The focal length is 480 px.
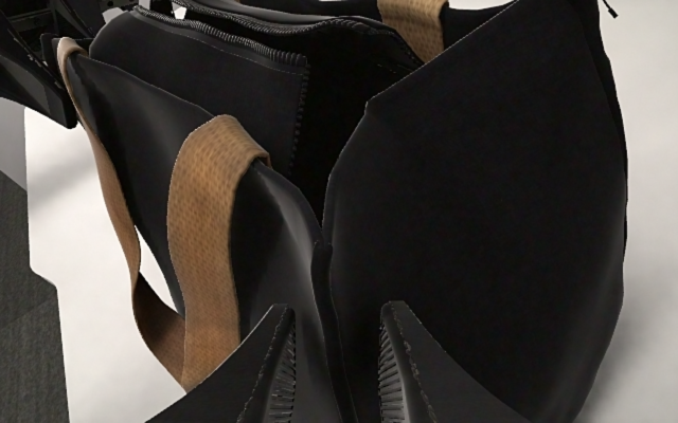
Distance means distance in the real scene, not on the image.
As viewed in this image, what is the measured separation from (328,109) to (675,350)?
9.41 inches

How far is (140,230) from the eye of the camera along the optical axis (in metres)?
0.25

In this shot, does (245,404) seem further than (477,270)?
No

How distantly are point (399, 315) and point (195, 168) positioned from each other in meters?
0.07

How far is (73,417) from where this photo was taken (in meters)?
0.32

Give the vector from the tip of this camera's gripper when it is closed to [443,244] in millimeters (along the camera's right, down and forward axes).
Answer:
(31, -21, 22)

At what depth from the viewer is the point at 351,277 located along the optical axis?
0.356ft

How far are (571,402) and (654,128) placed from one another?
200 millimetres

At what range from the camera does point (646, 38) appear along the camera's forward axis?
361 mm

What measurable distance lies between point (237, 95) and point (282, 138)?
1.09 inches

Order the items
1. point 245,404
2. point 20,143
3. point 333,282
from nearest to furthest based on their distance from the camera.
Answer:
point 245,404, point 333,282, point 20,143

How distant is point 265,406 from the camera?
0.07 m

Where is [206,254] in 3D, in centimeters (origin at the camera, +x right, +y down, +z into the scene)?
(-3.8, 1.2, 13.9)

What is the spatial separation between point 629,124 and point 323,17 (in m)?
0.26

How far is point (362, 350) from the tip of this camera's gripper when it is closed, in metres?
0.007

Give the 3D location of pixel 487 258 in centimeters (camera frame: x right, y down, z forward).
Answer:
(4.5, 1.4, 14.7)

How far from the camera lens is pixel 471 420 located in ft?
0.22

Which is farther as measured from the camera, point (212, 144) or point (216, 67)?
point (216, 67)

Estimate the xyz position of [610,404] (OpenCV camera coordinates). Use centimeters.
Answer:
(12.6, 8.9, 22.3)

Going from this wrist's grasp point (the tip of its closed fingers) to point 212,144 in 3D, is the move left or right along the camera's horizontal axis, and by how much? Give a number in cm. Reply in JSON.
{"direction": "left", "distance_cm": 3.2}

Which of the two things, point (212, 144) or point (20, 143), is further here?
point (20, 143)

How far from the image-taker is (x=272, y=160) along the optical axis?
138 mm

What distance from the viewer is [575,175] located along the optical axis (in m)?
0.14

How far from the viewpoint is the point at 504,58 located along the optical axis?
0.409ft

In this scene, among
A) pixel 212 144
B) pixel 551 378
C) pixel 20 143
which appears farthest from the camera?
pixel 20 143

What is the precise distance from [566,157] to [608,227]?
3.6 centimetres

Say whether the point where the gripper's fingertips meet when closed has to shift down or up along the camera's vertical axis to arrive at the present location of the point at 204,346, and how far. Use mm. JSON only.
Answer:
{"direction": "down", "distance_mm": 21}
